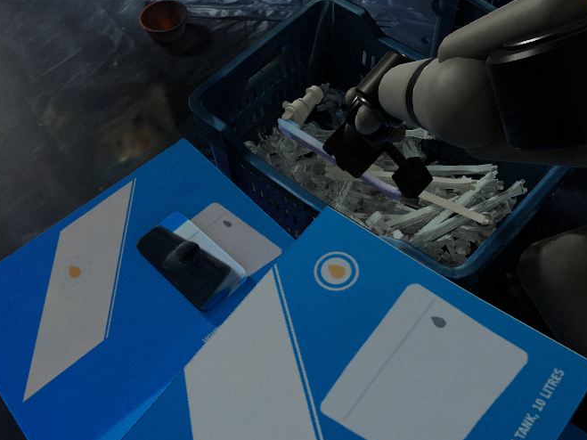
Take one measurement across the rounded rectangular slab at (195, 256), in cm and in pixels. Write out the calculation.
Real span ≈ 9.2 cm
Edges: (170, 282), (211, 240)
Span in the image = √((211 - 170)² + (282 - 240)²) = 59 px
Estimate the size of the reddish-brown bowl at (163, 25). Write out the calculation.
Real span ≈ 11.0 cm
Edges: (139, 20), (185, 20)
Span in the image = 185 - 139 = 46 px
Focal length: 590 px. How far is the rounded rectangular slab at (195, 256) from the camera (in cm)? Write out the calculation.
Distance = focal length × real span / span in the image = 590 × 9.2 / 59 = 92.0 cm
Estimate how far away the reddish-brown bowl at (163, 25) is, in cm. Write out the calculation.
Distance = focal length × real span / span in the image = 590 × 11.0 / 46 = 141.1 cm
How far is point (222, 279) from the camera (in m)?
0.87
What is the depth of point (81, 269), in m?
0.92
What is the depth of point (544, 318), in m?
0.81
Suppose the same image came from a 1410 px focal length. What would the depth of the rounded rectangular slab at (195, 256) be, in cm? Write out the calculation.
Distance = focal length × real span / span in the image = 1410 × 9.2 / 59 = 219.9 cm
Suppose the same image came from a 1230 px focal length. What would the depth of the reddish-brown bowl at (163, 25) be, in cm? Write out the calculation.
Distance = focal length × real span / span in the image = 1230 × 11.0 / 46 = 294.1 cm
